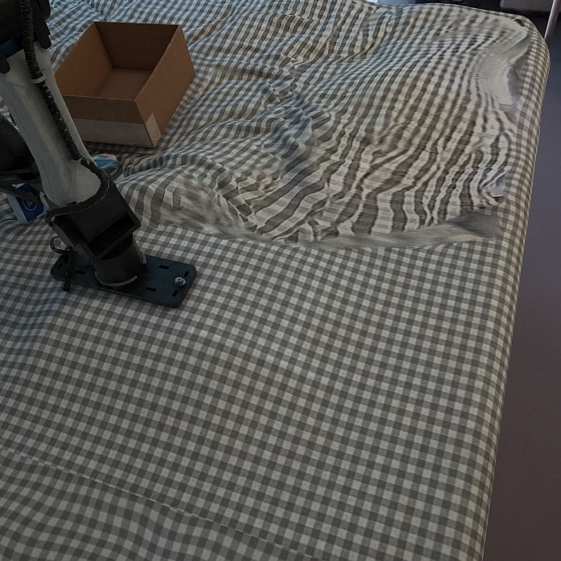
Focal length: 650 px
Input: Does the camera see the brown cardboard box @ (107, 62) from a shorter distance than the surface at (60, 512)?
Output: No
Input: Camera-to-surface at (47, 522) range? Reply in plain English.
Output: The distance between the lens and the surface at (47, 522) is 0.748 meters.
Input: Can you tell how far the surface at (341, 91) is from the camera? Reply in plain English.
Output: The surface at (341, 91) lies at roughly 1.155 meters from the camera.
Input: Okay, the surface at (376, 472) versus the surface at (97, 293): which one's closer to the camera? Reply in plain English.
Output: Out of the surface at (376, 472) and the surface at (97, 293), closest to the camera is the surface at (376, 472).
Input: I want the one farther from the camera, the surface at (200, 551) or the surface at (505, 238). Reply in plain English.
Output: Of the two, the surface at (200, 551) and the surface at (505, 238), the farther is the surface at (505, 238).
